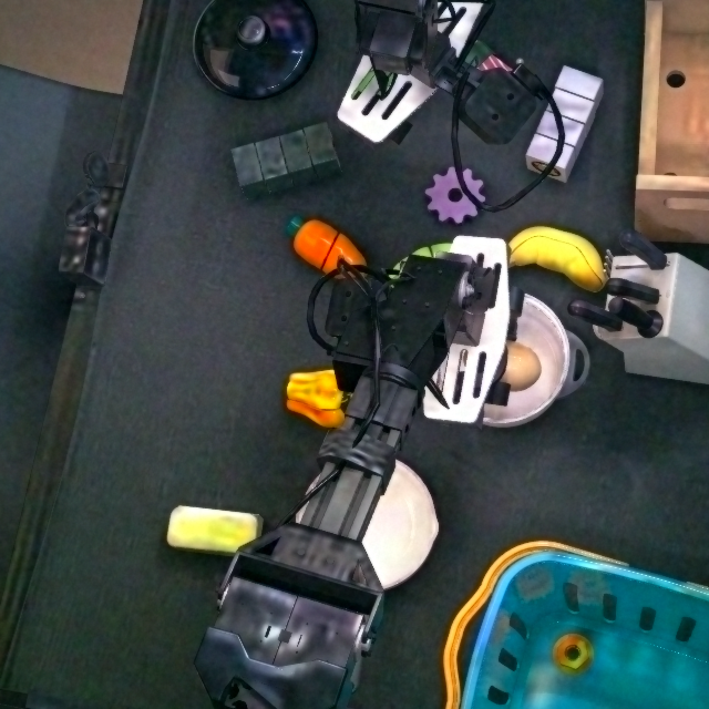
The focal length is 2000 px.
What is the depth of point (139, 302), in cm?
180.7
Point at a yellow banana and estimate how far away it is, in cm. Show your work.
Location: (568, 247)
Opposite edges: (555, 270), (566, 231)
Size in pixels = sqrt((566 - 555)^2 + (270 - 231)^2) = 41 px
Real size: about 3.5 cm
Distance = focal length * real size / size in pixels = 2000 * 3.5 / 41 = 170.7 cm
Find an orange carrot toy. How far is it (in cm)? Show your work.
Location: (319, 247)
Opposite edges: (300, 255), (318, 220)
Size in pixels = sqrt((318 - 300)^2 + (255 - 220)^2) = 39 px
Real size: about 3.5 cm
Distance = focal length * real size / size in pixels = 2000 * 3.5 / 39 = 179.5 cm
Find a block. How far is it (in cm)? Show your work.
Location: (297, 160)
Opposite edges: (291, 133), (305, 183)
Size in pixels = sqrt((305 - 291)^2 + (183 - 133)^2) = 52 px
Real size: about 4.9 cm
Distance = focal length * real size / size in pixels = 2000 * 4.9 / 52 = 188.5 cm
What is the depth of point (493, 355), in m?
1.549
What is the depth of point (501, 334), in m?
1.551
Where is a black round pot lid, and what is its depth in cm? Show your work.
Location: (277, 47)
Opposite edges: (192, 50), (316, 50)
Size in pixels = 316 - 192 = 124 px
Real size: about 11.6 cm
Distance = focal length * real size / size in pixels = 2000 * 11.6 / 124 = 187.1 cm
